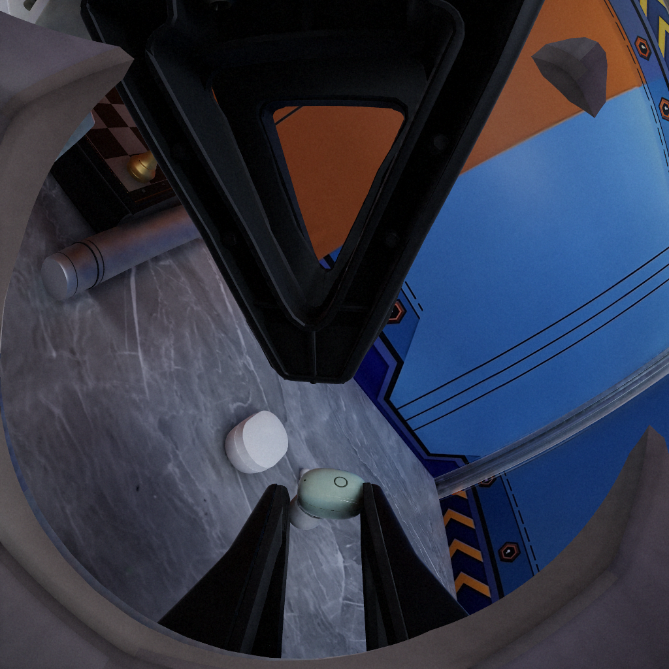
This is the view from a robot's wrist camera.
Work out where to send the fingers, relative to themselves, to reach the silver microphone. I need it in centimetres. left 14.0, up 5.7, forward 15.1
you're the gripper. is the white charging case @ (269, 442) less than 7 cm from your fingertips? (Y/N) N
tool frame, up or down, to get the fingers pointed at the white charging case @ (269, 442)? down
